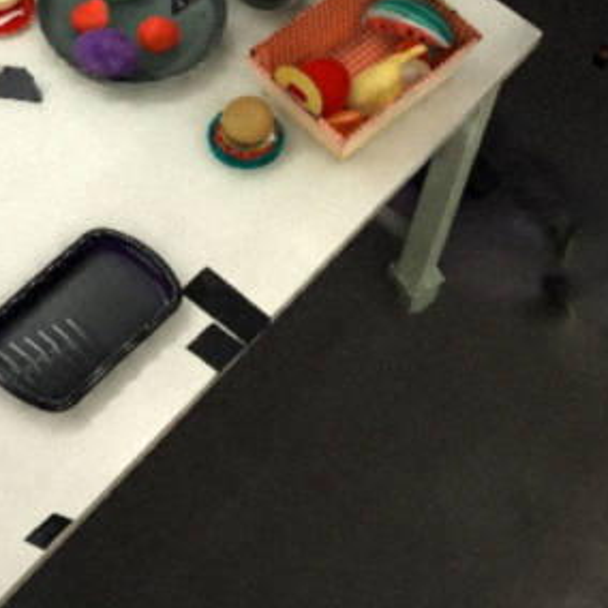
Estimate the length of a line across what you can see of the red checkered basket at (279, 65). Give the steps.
Real span ≈ 18.2 cm
Edges: (321, 0), (408, 106)
Span in pixels = √((408 - 321)² + (106 - 0)²) = 137 px
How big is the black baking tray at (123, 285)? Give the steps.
Real span ≈ 24.7 cm
Edges: (2, 387), (151, 249)
Span in pixels = √((151 - 2)² + (387 - 249)²) = 203 px
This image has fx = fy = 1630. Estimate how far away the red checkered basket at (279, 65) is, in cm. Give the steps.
Distance = focal length · real span / span in pixels = 1630 · 18.2 / 137 = 216.5 cm
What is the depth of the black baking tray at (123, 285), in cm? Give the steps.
Distance = focal length · real span / span in pixels = 1630 · 24.7 / 203 = 198.3 cm
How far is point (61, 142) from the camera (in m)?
2.089
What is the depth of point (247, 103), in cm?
208.9
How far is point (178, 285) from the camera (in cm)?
198.1
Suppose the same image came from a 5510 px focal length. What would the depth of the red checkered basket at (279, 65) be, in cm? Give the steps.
Distance = focal length · real span / span in pixels = 5510 · 18.2 / 137 = 732.0 cm
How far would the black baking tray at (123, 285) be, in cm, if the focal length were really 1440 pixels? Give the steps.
Distance = focal length · real span / span in pixels = 1440 · 24.7 / 203 = 175.2 cm
